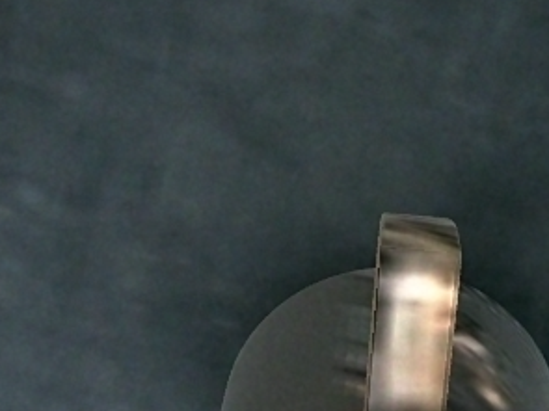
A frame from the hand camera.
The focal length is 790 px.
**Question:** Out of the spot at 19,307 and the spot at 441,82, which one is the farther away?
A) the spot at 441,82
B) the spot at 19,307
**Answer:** B

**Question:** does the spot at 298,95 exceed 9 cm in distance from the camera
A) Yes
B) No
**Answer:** A

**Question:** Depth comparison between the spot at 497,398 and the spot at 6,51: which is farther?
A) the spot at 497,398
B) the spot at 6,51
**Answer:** B

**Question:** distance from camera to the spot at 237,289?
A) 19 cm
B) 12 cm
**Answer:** A

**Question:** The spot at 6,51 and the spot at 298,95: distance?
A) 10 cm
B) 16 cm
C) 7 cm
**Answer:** C

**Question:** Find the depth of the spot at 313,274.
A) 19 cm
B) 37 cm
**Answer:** A

